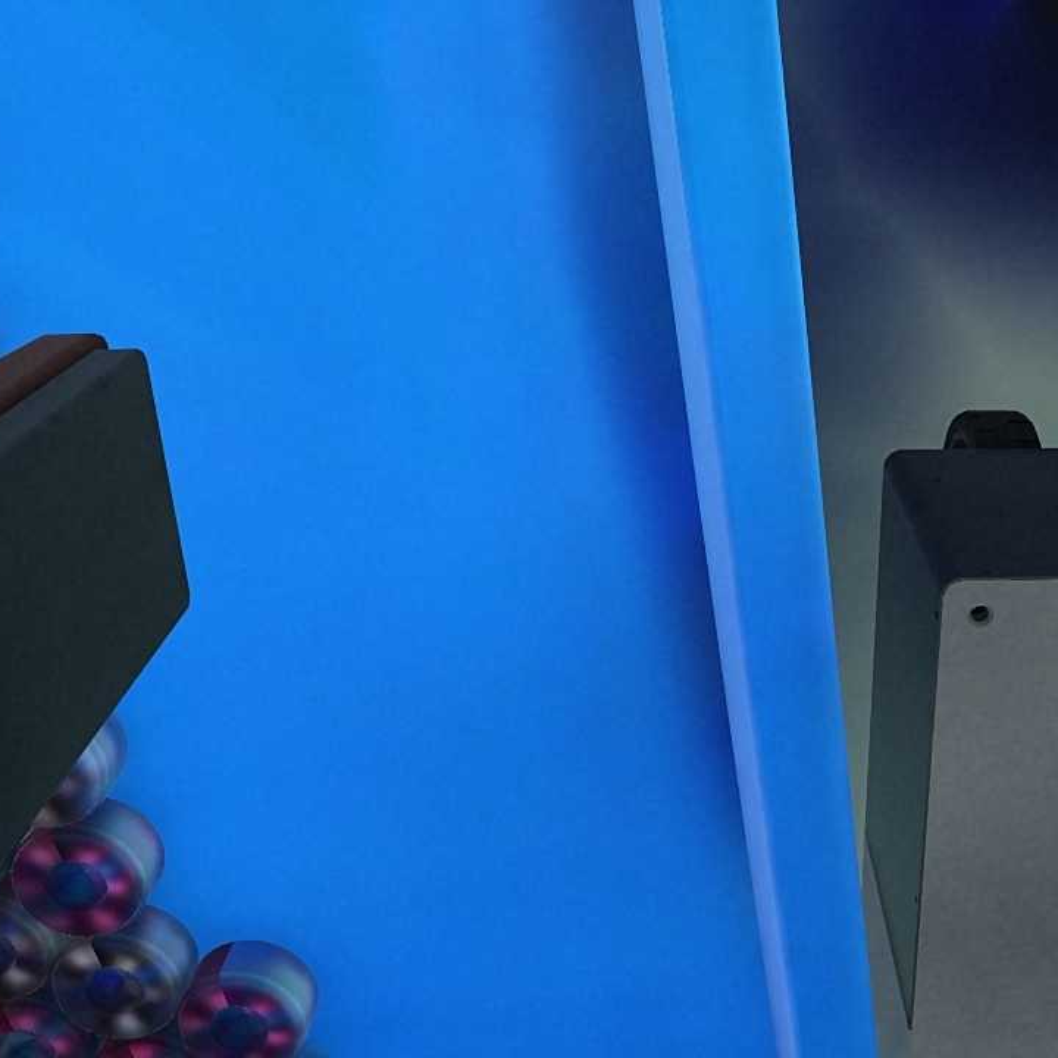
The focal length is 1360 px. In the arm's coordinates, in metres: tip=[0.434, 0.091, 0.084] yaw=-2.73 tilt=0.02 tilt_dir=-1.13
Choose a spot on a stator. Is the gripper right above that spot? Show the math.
Stator: at (119, 851)
Where the gripper would land: (694, 182)
Offset right in the picture ≈ -0.149 m
Offset up in the picture ≈ -0.174 m
Picture right, in the arm's axes = (cos(yaw), sin(yaw)) = (cos(-2.73), sin(-2.73)) = (-0.916, -0.400)
Picture up, in the arm's axes = (-sin(yaw), cos(yaw)) = (0.400, -0.916)
Move = offset right × picture right + offset up × picture up = -0.149 × (-0.916, -0.400) + (-0.174) × (0.400, -0.916) = (0.067, 0.219) m
Target = tip + move = (0.434, 0.091) + (0.067, 0.219) = (0.501, 0.310) m
Length of the move = √(0.067² + 0.219²) = 0.229 m
Lined up (within 0.02 m)? 0.229 ≥ 0.02, so no
